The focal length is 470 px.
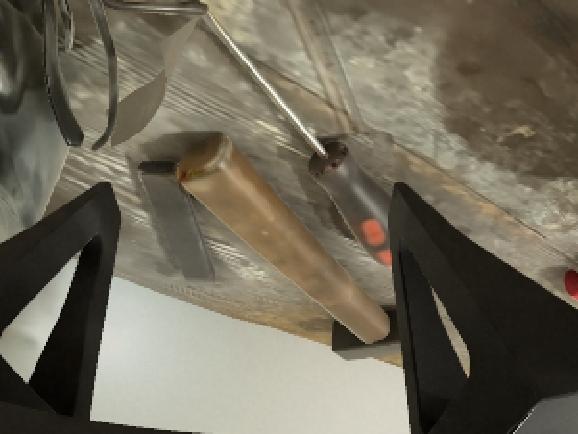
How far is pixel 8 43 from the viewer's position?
0.555 ft

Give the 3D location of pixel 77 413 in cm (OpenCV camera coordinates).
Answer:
(-5.1, 4.9, 10.0)

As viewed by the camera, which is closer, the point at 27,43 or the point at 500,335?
the point at 500,335

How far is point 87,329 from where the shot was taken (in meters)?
0.11

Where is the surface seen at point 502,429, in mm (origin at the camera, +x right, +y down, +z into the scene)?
(30, 31, 57)

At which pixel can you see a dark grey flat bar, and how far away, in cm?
(158, 173), 26.4 cm

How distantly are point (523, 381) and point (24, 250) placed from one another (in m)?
0.09

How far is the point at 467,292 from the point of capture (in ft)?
0.23

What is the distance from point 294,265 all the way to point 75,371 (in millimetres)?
209

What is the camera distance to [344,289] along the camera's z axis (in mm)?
340

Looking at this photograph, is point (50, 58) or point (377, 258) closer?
point (50, 58)

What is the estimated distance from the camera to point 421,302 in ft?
0.36

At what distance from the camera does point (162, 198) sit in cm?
28.1

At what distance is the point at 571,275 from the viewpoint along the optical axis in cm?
33.9

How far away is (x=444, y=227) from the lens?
0.302 feet

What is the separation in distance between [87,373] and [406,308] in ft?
0.26

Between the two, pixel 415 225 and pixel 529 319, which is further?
pixel 415 225

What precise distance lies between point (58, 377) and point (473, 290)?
0.10 metres

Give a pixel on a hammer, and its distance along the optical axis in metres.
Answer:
(240, 204), 0.254 metres
